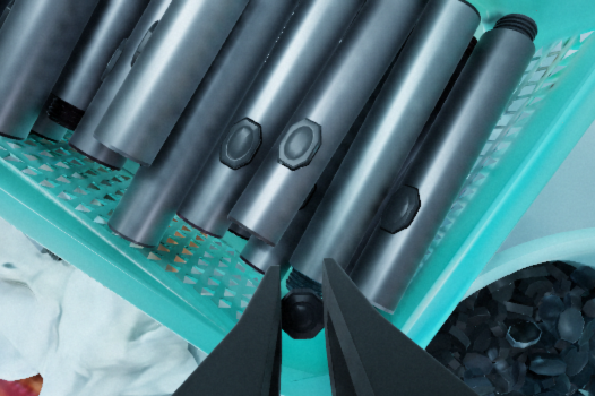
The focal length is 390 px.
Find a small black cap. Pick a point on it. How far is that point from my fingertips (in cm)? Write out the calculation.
Where the fingertips would meet: pixel (301, 278), depth ≈ 11.6 cm
Small black cap: pixel (295, 325), depth ≈ 11.4 cm
Ahead = object depth − fingertip depth = 11.4 − 11.6 = -0.2 cm
Right of the fingertips ≈ -0.2 cm
Down from the fingertips ≈ 1.3 cm
Total distance = √(ahead² + right² + down²) = √((-0.2)² + (-0.2)² + 1.3²) = 1.3 cm
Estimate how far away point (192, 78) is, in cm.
15.9
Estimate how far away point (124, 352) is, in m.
0.248
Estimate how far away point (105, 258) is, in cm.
17.6
